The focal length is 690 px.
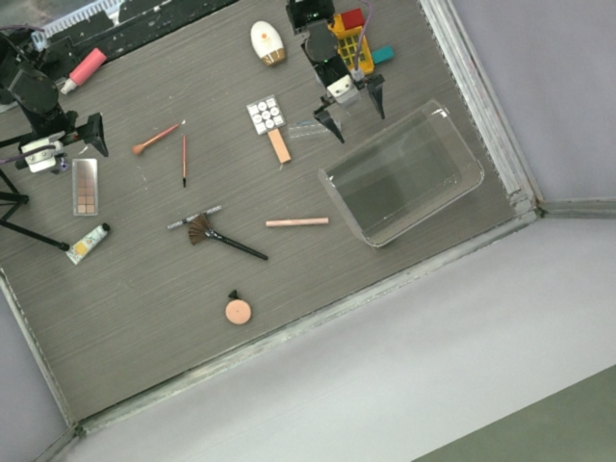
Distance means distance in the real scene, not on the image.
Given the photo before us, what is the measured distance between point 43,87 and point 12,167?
23.37 inches

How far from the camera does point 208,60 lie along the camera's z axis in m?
1.550

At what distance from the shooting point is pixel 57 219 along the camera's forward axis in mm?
1561

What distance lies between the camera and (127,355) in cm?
156.8

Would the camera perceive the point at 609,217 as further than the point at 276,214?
No

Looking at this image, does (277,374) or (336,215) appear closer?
(277,374)

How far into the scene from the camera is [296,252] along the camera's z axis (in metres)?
1.560

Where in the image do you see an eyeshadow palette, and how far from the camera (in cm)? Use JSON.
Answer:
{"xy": [80, 173], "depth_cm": 154.6}

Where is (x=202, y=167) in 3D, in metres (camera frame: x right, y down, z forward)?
(-0.237, -0.142, 1.556)

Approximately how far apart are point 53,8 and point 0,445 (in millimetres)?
933

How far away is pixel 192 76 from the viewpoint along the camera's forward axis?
1.551m

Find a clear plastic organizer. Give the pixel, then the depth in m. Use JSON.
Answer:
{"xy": [419, 168], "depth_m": 1.235}

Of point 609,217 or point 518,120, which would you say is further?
point 518,120

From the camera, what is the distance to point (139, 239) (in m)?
1.561

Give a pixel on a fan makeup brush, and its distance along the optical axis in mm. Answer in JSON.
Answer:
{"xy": [198, 230], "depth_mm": 1549}

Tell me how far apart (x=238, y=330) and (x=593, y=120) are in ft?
2.805

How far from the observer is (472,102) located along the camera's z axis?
1.576 m

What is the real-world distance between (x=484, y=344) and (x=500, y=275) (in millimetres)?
366

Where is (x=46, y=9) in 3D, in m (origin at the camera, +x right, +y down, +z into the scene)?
(-0.582, -0.495, 1.545)

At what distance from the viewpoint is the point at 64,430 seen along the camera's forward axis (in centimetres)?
159.9
